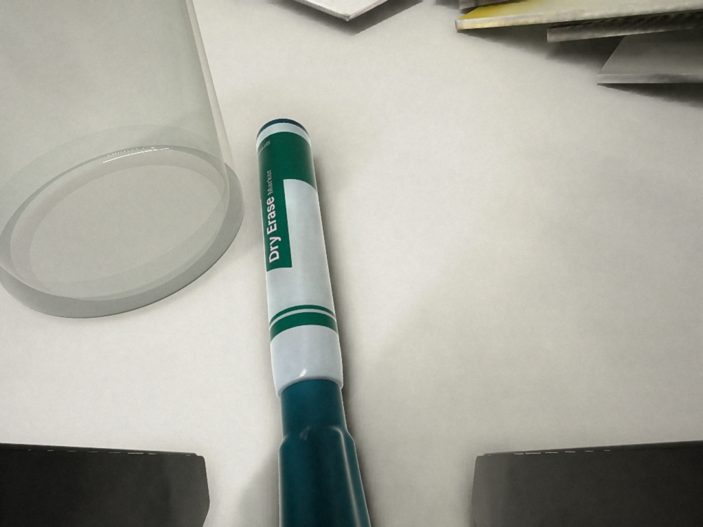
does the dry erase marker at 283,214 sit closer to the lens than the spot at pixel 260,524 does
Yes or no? No
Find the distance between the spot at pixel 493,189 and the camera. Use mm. It's 157 mm away.
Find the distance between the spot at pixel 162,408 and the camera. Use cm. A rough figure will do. Estimated at 11 cm.
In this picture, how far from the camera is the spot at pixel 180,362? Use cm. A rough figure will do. 12 cm, roughly.
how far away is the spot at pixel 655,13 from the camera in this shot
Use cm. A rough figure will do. It's roughly 18 cm from the lens.
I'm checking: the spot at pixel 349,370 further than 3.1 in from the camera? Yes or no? Yes
